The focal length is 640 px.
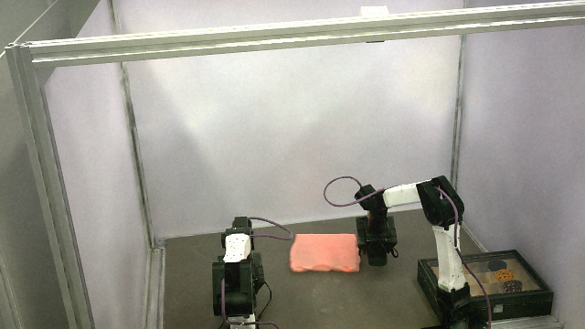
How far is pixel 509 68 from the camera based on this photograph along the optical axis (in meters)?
2.02

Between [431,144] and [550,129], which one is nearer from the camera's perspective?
[550,129]

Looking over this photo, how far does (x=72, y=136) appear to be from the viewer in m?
1.31

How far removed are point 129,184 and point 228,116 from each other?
1.432ft

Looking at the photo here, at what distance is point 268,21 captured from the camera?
7.204 ft

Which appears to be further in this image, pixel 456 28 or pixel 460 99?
pixel 460 99

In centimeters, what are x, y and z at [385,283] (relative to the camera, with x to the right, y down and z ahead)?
(30.6, 39.3, 210.1)

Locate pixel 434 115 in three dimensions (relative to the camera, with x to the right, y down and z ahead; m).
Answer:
(0.545, -0.188, 2.447)

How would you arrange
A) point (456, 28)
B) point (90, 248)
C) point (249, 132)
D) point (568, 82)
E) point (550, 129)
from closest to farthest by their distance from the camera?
point (456, 28)
point (90, 248)
point (568, 82)
point (550, 129)
point (249, 132)

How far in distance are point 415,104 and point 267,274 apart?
2.792ft

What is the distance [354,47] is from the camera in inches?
89.98

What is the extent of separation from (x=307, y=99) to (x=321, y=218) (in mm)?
508

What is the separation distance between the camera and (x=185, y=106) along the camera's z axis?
2268mm

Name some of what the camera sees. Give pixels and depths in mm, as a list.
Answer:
- pink folded cloth (315,249): 2288 mm

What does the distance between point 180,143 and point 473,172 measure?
1088mm

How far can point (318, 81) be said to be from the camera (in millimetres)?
2314

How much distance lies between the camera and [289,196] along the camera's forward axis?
8.144 feet

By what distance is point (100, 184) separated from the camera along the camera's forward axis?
5.143 ft
